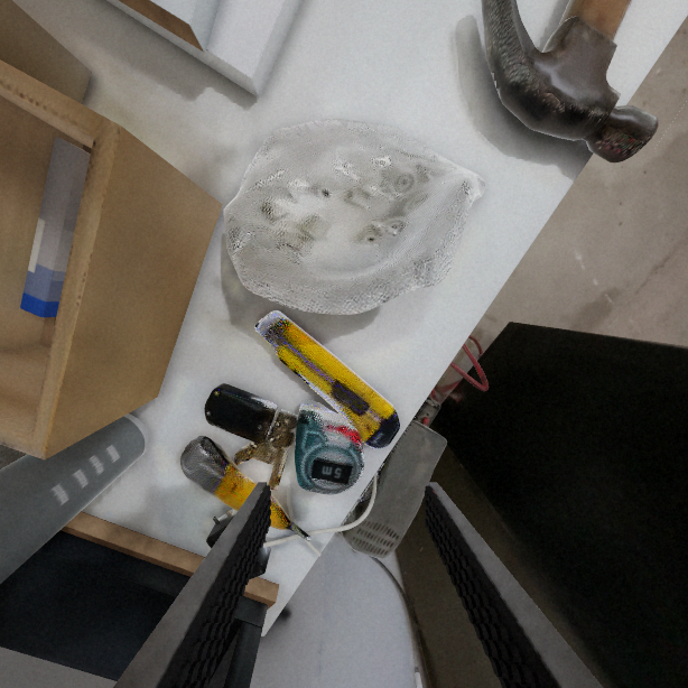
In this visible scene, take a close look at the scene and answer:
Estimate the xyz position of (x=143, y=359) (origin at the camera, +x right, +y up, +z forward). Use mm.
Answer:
(-141, -10, 159)

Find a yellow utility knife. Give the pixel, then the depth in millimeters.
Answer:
(306, 351), 178 millimeters

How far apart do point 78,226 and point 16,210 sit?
0.098 m

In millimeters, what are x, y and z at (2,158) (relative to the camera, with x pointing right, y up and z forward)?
(-187, 102, 123)

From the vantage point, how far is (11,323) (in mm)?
156

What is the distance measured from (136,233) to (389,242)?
0.455ft

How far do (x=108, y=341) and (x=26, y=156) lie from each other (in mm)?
120

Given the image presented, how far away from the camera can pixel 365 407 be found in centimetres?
18.9

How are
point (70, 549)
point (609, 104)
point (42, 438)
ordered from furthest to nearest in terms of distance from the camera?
1. point (70, 549)
2. point (609, 104)
3. point (42, 438)

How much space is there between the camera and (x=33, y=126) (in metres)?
0.128

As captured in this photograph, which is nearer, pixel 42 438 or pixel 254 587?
pixel 42 438

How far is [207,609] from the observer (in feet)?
0.200

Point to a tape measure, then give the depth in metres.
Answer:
(329, 465), 0.183 metres

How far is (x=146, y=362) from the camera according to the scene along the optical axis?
0.533ft

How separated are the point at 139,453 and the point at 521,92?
384 millimetres

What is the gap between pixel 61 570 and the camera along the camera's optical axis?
0.634 ft

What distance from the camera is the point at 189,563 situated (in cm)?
22.3

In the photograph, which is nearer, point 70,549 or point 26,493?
point 26,493

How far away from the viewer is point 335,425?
7.22 inches
